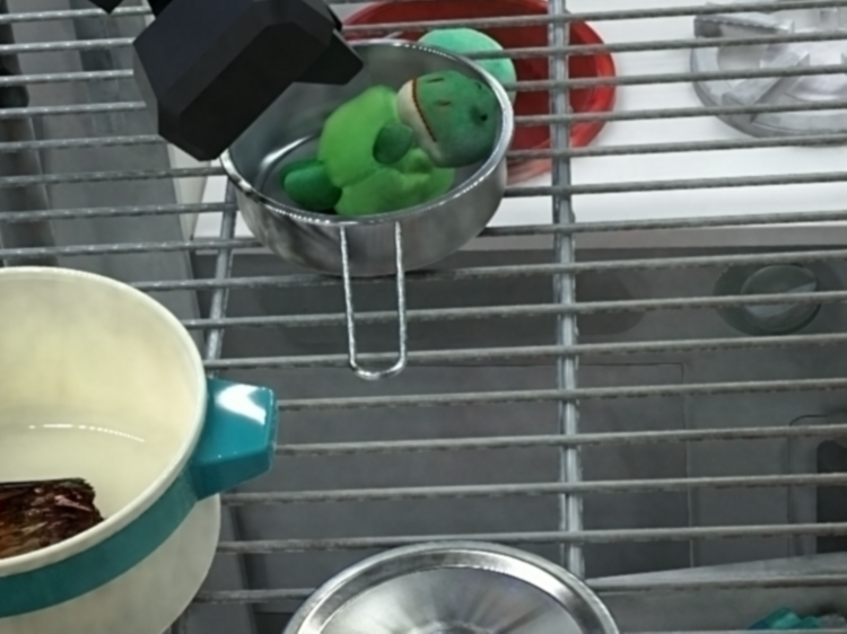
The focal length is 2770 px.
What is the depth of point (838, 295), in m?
0.874
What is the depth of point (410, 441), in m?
0.843
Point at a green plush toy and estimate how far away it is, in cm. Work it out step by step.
Position in the image: (395, 158)
Opposite edges: (278, 173), (496, 122)
Apparent size = √((496 − 278)² + (173 − 122)²) = 224 px
Physical size ≈ 7.7 cm
Depth = focal length × physical size / apparent size = 2770 × 7.7 / 224 = 95.2 cm
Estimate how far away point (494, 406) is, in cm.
141.3
